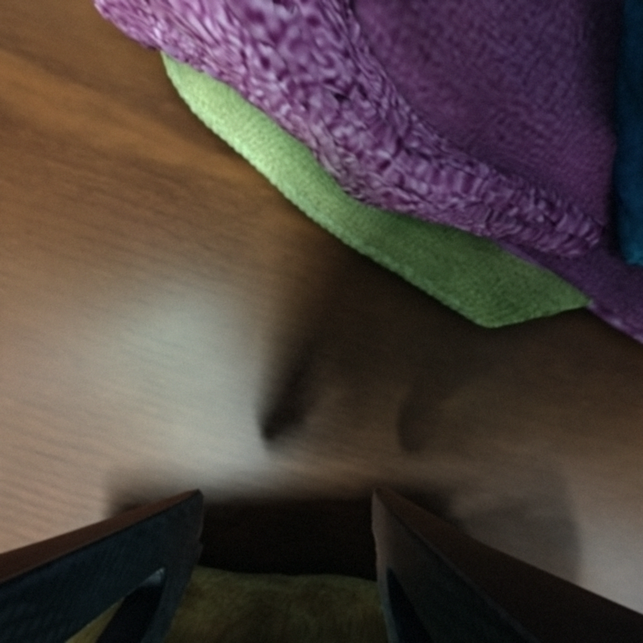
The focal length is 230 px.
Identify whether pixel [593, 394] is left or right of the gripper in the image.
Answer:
right
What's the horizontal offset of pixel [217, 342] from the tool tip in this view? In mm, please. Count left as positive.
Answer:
26
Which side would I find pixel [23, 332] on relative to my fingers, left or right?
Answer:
left
